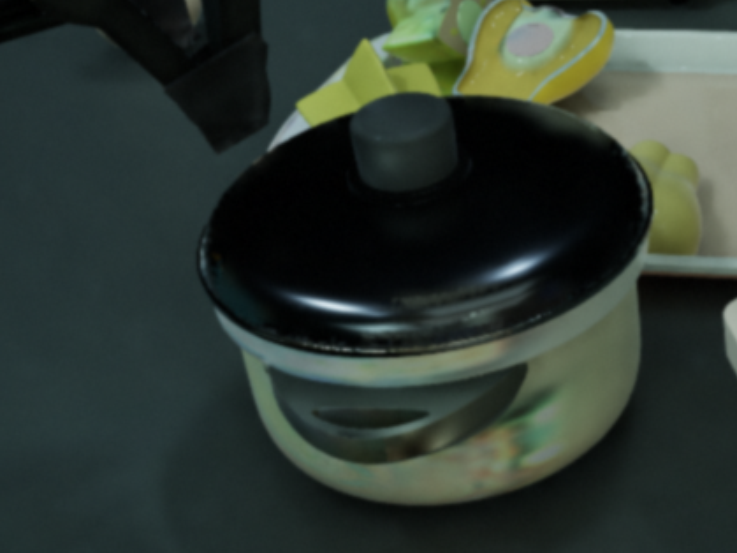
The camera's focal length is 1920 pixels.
the depth at the black pot lid at (349, 198) (cm)?
Around 49.3 centimetres.

I need to know: is the spot at pixel (9, 69) over 200 centimetres from the camera? Answer yes or no.
no

Compare the spot at pixel (18, 273) with the spot at pixel (491, 331): which one is closer to the camera?
The spot at pixel (491, 331) is closer.

depth from camera for the spot at pixel (700, 101)
(in cm)
Somewhere near 66.1 centimetres.

Measure how far the black pot lid at (349, 198) and the spot at pixel (18, 273) are from each other. (in cm)
About 18.5 centimetres.

how far away is the spot at pixel (688, 432) from the camera in this shot
(in cm)
It's 51.2 centimetres away.

Taking depth into account, what's the distance between the spot at pixel (250, 400) and the spot at pixel (700, 101) (cm)?
That's roughly 20.5 centimetres.

What depth would a depth sensor at the camera report for the spot at pixel (250, 400) (cm)?
The camera is 55.7 centimetres from the spot at pixel (250, 400).

